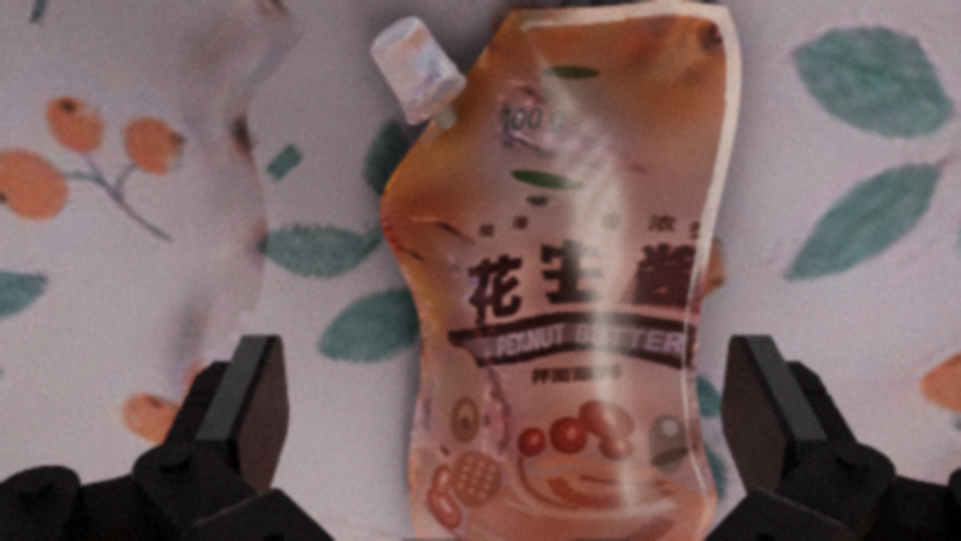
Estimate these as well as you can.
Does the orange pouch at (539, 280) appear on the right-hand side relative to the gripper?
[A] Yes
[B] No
A
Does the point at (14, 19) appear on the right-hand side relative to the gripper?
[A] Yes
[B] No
B
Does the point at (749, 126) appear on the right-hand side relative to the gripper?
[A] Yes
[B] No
A
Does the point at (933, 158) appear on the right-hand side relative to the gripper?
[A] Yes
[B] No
A
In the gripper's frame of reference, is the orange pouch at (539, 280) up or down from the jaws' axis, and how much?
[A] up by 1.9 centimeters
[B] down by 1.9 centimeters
B
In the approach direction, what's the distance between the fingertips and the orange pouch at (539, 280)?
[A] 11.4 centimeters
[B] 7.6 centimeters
B
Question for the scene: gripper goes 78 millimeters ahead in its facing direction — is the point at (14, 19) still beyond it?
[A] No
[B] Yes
B
